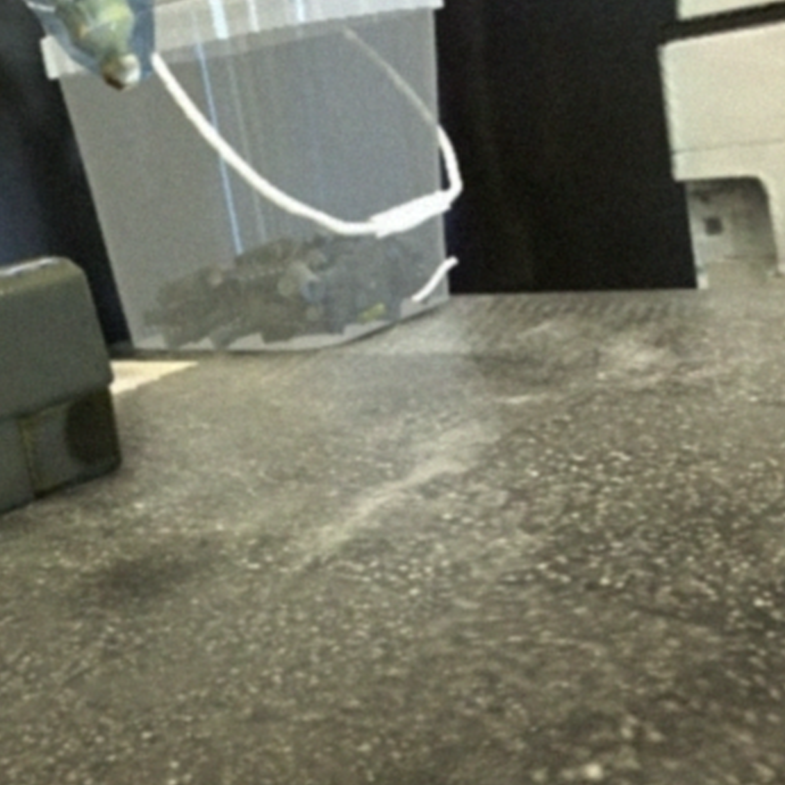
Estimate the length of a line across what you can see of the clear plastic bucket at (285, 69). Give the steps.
Physical size ≈ 24.0 cm
Edge pixels: (91, 195), (438, 126)
Size in pixels = √((438 − 91)² + (195 − 126)²) = 354 px
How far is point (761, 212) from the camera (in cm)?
105.8
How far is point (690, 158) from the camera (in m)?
1.059
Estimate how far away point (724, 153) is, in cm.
103.7
